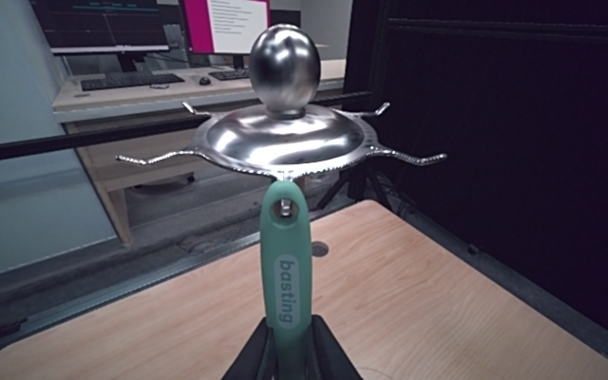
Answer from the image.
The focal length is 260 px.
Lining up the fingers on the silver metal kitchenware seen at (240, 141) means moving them 0.018 m left and 0.061 m up.
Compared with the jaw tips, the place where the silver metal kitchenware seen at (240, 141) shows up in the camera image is higher.
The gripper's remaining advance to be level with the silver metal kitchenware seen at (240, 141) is 0.032 m.
